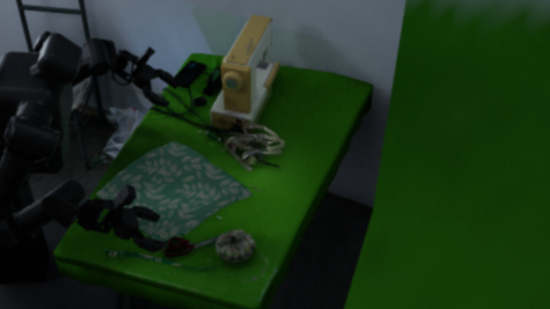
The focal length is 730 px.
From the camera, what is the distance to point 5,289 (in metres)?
2.79

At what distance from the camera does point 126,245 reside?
2.40 meters

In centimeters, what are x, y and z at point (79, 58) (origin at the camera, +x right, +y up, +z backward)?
(-59.3, 29.1, -222.1)

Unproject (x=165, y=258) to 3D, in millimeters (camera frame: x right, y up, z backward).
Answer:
(-354, -335, -2361)

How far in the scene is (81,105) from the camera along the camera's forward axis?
13.301ft

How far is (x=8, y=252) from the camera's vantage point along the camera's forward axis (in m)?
2.69

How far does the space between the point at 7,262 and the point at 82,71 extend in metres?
0.76

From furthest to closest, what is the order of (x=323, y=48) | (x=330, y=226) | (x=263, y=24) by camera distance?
1. (x=330, y=226)
2. (x=323, y=48)
3. (x=263, y=24)

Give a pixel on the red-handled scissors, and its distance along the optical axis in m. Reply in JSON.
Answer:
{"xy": [176, 248], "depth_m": 2.376}

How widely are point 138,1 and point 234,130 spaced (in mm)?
981

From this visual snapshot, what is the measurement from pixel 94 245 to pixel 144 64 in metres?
0.73

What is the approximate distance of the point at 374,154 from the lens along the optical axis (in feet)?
10.87

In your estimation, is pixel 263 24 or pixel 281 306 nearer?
pixel 263 24

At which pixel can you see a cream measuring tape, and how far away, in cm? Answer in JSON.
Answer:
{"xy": [246, 138], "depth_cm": 274.8}

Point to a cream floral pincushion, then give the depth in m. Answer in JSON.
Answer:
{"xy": [228, 245], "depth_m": 2.331}

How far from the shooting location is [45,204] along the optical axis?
2073mm

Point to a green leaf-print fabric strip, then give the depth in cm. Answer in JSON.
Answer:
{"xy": [109, 252], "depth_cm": 236.8}

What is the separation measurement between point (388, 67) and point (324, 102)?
29.7 cm

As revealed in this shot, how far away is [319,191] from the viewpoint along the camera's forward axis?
2.62 m

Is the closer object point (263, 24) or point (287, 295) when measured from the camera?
point (263, 24)

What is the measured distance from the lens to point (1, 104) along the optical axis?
2172mm
